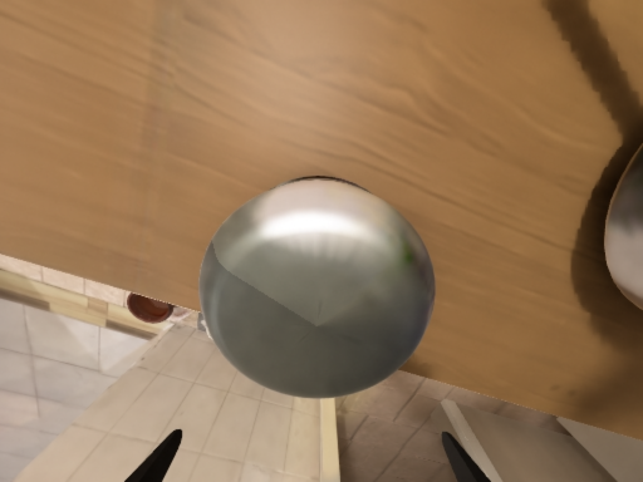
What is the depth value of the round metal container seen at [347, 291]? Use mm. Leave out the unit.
74
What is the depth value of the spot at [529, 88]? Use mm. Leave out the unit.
105
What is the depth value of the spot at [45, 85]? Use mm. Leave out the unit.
105
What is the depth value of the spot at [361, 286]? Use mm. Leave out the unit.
73
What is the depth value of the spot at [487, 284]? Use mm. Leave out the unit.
142
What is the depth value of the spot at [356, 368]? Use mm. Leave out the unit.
86
